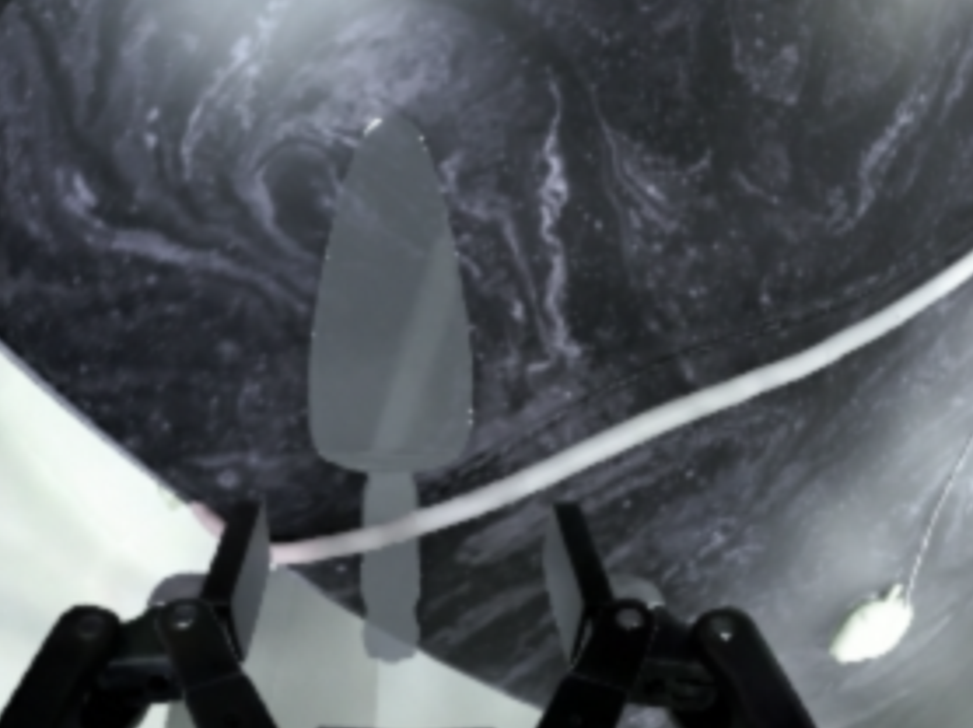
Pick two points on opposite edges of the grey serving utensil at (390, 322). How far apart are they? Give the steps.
True span ≈ 5.0 cm
Edge pixels: (315, 322), (465, 322)
Span in the image = 465 - 315 = 150 px
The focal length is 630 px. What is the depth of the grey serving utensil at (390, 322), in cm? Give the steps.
Depth = focal length × true span / span in the image = 630 × 5.0 / 150 = 21.0 cm
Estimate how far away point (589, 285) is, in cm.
21.5
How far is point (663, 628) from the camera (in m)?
0.107
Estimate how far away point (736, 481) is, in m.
0.242
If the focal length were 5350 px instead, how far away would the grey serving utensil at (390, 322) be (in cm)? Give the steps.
Depth = focal length × true span / span in the image = 5350 × 5.0 / 150 = 178.3 cm
